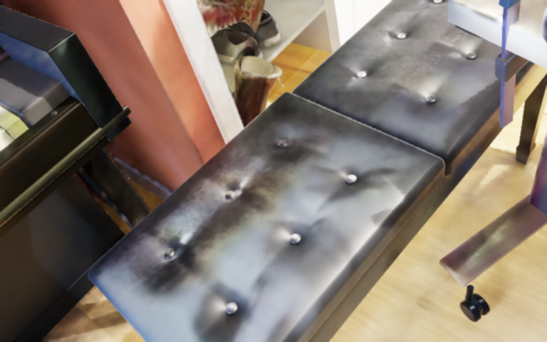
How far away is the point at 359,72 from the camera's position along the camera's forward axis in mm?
935

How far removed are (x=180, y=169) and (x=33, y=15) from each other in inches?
18.67

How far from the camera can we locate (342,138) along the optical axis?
805 mm

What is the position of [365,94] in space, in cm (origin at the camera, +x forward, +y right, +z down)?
(88.0, 17.0, -14.2)

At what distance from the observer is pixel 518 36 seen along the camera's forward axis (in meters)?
0.518

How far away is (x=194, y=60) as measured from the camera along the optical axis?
0.896 m

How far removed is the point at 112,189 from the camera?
0.867m

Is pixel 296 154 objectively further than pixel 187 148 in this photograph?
No

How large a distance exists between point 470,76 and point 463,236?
0.485m

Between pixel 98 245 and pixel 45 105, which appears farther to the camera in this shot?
pixel 98 245

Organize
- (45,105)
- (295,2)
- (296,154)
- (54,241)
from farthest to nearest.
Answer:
(295,2)
(54,241)
(296,154)
(45,105)

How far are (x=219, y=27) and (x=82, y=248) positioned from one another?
0.674 meters

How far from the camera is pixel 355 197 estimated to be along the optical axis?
2.375 ft

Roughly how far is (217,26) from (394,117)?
0.590m

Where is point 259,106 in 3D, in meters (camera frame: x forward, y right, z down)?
(1.348, -0.040, -0.184)

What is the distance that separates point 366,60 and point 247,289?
1.732 feet

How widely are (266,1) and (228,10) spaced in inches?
19.83

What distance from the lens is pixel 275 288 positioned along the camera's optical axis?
65.4 cm

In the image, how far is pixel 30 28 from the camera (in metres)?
0.619

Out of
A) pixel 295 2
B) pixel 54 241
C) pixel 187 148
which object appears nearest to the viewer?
pixel 187 148

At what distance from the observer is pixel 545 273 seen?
1076 mm

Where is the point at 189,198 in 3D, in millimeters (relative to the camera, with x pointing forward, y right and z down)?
(797, -141, 46)
